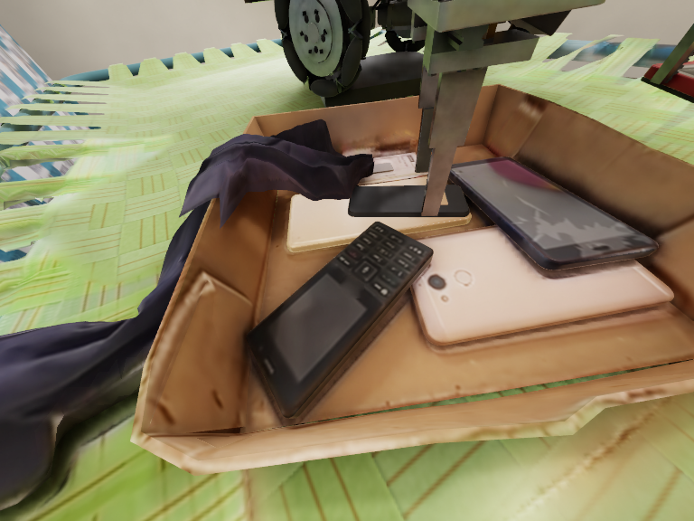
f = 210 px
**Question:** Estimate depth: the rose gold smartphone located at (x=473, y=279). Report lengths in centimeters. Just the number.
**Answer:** 14.7

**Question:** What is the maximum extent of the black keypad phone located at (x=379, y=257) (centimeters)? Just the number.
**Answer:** 13.3

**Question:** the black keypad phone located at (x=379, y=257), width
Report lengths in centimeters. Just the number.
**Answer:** 5.7

